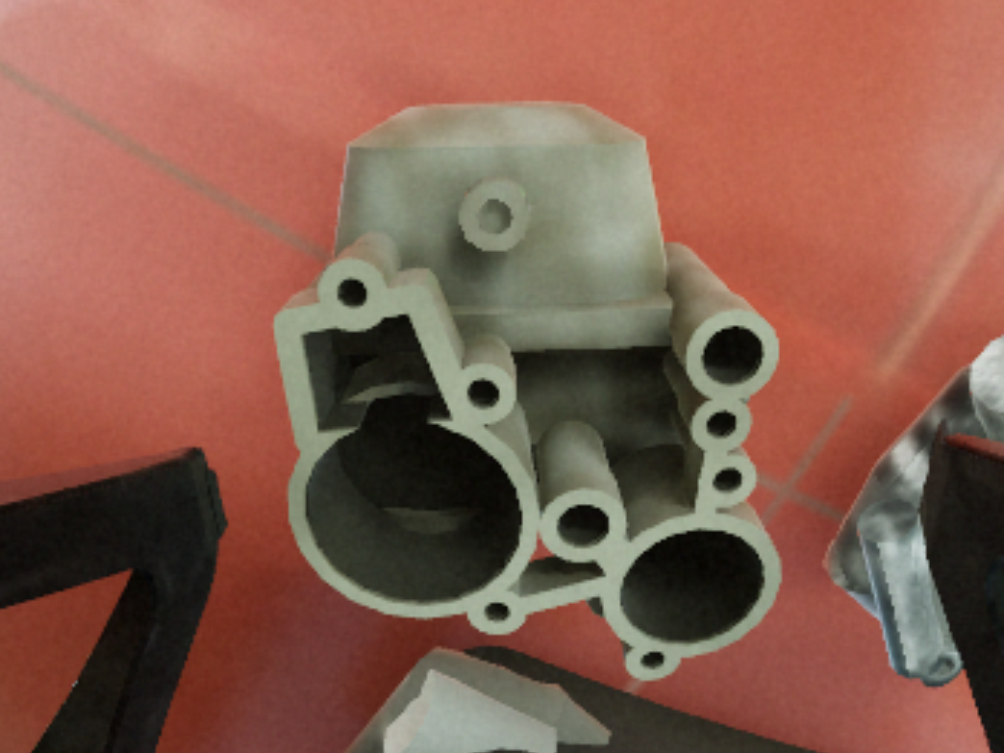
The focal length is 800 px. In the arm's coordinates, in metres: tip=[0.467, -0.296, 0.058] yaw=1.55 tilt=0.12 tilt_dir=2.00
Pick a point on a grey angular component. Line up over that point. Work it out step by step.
Grey angular component: at (457, 696)
Spot straight below the gripper: (551, 382)
Offset right in the picture ≈ -0.022 m
Offset up in the picture ≈ -0.080 m
Picture right, in the arm's axes = (cos(yaw), sin(yaw)) = (cos(1.55), sin(1.55)) = (0.021, 1.000)
Picture up, in the arm's axes = (-sin(yaw), cos(yaw)) = (-1.000, 0.021)
Move = offset right · picture right + offset up · picture up = -0.022 · (0.021, 1.000) + (-0.080) · (-1.000, 0.021) = (0.080, -0.024) m
New position = tip + move = (0.467, -0.296) + (0.080, -0.024) = (0.547, -0.320) m
Distance to move = √(0.080² + (-0.024)²) = 0.084 m
Lined up to begin with (within 0.02 m)? 0.084 ≥ 0.02, so no
